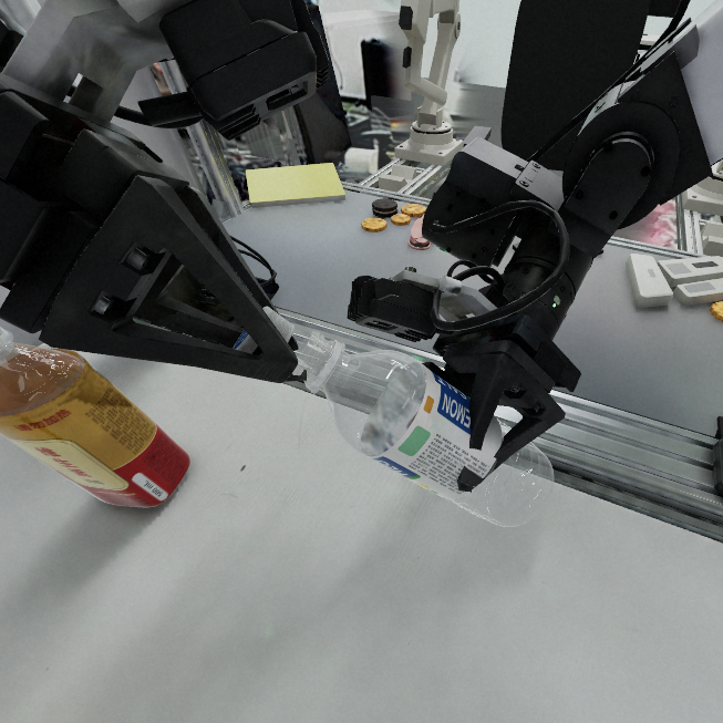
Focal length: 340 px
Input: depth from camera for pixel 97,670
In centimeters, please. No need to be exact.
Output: 26
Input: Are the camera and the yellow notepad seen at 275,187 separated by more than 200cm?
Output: No.
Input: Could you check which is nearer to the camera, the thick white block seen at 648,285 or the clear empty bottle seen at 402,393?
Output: clear empty bottle
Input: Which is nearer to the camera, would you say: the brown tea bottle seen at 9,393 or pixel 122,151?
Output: pixel 122,151
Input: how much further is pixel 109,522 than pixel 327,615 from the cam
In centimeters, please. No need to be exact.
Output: 11
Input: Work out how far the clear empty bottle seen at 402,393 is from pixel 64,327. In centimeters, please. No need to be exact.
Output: 13
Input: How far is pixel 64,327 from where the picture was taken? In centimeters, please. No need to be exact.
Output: 15
